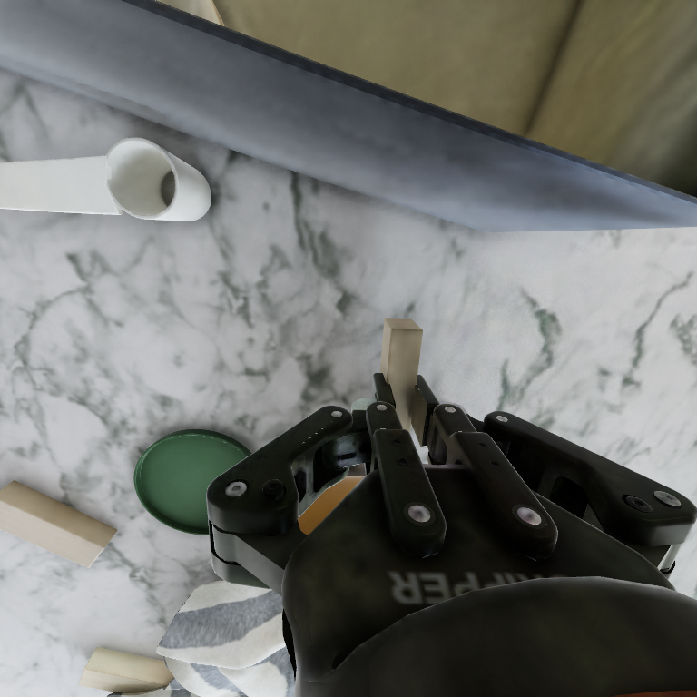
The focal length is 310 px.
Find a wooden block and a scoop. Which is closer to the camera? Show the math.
Wooden block: at (398, 349), depth: about 14.8 cm
Scoop: at (74, 186), depth: about 12.6 cm
Depths: 12.6 < 14.8
Closer to the camera: scoop
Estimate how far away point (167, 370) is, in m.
0.194
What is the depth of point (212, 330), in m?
0.188
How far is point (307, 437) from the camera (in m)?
0.103
